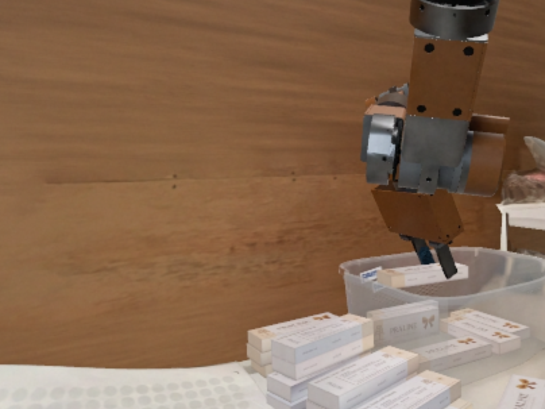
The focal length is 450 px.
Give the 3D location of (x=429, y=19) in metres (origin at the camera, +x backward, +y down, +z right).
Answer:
(-0.281, -0.121, 0.105)

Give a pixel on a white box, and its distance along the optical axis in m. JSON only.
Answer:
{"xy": [529, 405], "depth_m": 0.494}

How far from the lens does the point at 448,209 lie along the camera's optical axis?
645mm

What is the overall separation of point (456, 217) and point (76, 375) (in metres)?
0.583

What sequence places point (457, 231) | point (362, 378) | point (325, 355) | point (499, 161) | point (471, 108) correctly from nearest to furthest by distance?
point (471, 108) < point (499, 161) < point (362, 378) < point (325, 355) < point (457, 231)

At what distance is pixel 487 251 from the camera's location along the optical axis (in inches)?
34.17

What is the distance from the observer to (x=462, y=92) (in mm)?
302

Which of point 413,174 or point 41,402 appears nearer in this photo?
point 413,174

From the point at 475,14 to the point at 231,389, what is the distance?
1.885 ft

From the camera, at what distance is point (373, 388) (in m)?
0.519

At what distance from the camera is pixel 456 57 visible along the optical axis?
0.287 m

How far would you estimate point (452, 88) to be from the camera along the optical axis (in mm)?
302

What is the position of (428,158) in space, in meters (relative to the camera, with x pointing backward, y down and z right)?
(-0.347, -0.038, 0.128)

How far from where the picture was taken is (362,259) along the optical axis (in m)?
0.840

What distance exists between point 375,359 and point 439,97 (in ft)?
1.261

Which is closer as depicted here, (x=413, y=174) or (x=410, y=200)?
(x=413, y=174)

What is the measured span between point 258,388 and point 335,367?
0.117m

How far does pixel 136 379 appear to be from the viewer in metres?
0.688

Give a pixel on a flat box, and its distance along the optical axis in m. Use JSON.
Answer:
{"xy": [431, 277], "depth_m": 0.714}
